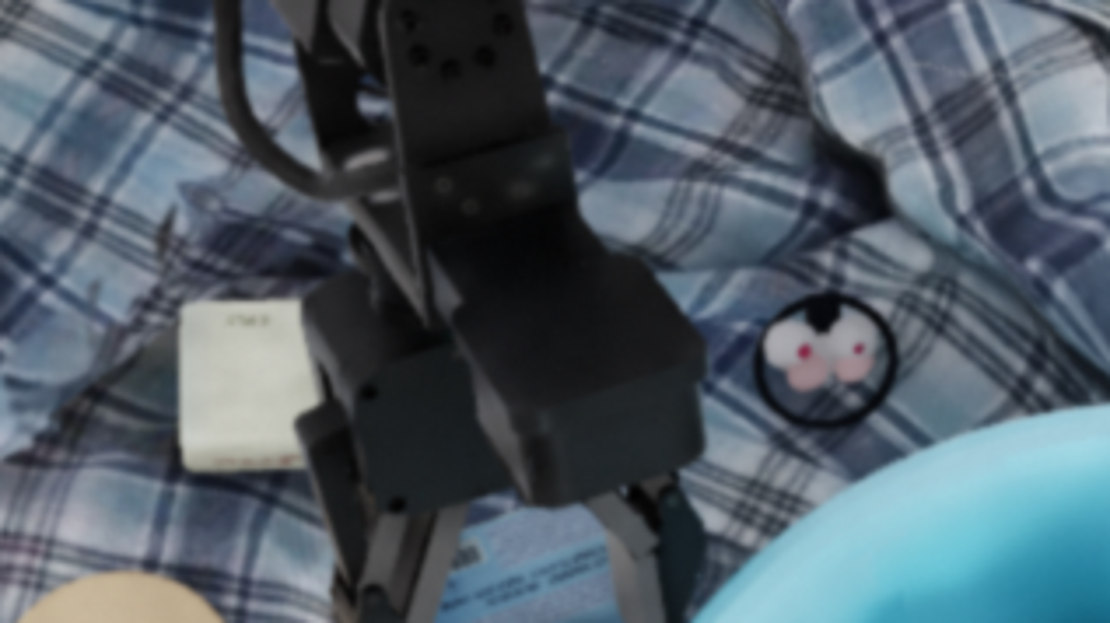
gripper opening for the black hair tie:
5 cm
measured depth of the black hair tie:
77 cm
